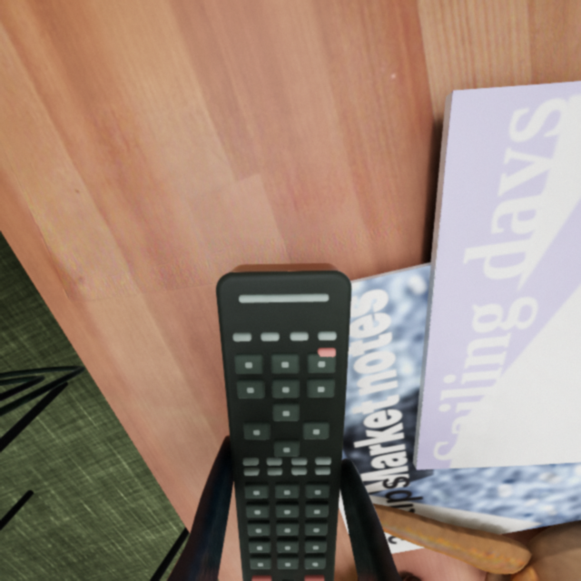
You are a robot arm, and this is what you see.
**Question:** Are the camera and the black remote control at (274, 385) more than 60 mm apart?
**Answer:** Yes.

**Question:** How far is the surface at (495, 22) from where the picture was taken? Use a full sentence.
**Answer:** The camera's distance to the surface at (495, 22) comes out to 106 mm.

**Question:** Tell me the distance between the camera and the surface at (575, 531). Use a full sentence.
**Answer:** The depth of the surface at (575, 531) is 161 mm.

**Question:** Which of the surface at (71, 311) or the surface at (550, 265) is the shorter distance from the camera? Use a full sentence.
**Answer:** Checking the surface at (71, 311) against the surface at (550, 265), the one with less depth is the surface at (550, 265).

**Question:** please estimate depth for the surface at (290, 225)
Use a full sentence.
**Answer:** The surface at (290, 225) is at a depth of 129 mm.

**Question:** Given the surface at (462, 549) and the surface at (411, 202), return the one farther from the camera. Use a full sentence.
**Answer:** Looking at the surface at (462, 549) and the surface at (411, 202), the one further back is the surface at (462, 549).

